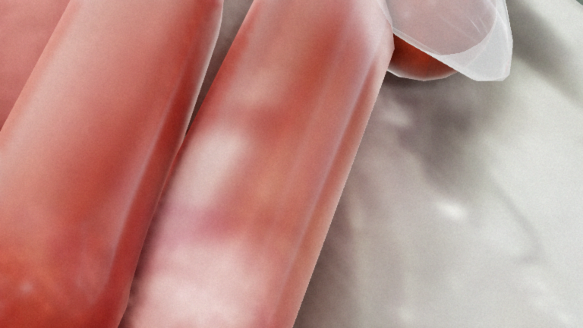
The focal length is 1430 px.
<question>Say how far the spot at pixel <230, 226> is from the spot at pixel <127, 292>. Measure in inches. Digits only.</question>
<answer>1</answer>
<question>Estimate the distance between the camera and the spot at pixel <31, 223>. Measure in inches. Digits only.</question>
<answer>12</answer>
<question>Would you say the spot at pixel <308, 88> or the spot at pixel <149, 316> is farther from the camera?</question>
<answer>spot at pixel <308, 88></answer>
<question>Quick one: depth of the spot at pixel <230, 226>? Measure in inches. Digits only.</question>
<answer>13</answer>
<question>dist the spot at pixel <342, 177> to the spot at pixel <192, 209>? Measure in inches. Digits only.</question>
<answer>2</answer>
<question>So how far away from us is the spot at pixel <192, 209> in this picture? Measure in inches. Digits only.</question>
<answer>13</answer>
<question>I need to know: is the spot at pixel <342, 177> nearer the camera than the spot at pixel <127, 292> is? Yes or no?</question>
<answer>No.</answer>
